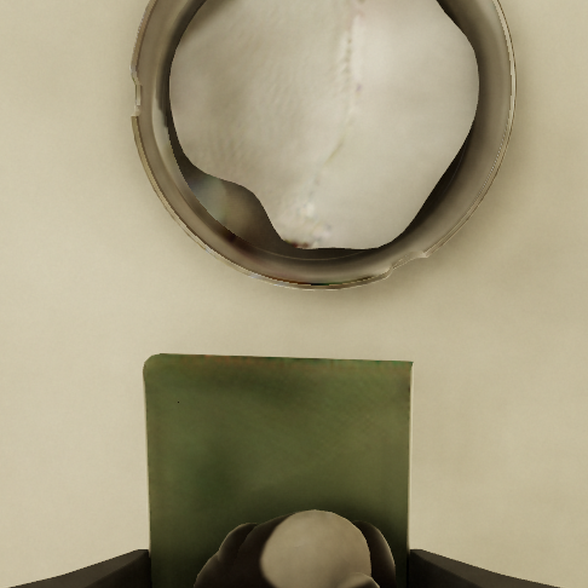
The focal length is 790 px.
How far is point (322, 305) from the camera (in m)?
0.206
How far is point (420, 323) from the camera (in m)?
0.207
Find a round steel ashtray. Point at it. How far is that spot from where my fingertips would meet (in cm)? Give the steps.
Where the fingertips would meet: at (278, 582), depth ≈ 14.1 cm
Round steel ashtray: at (265, 121), depth ≈ 18.7 cm
Forward = object depth - fingertip depth = 18.7 - 14.1 = 4.6 cm
Right of the fingertips ≈ -0.3 cm
Down from the fingertips ≈ -9.5 cm
Straight-line distance = √(forward² + right² + down²) = √(4.6² + (-0.3)² + (-9.5)²) = 10.6 cm
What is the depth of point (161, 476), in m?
0.132
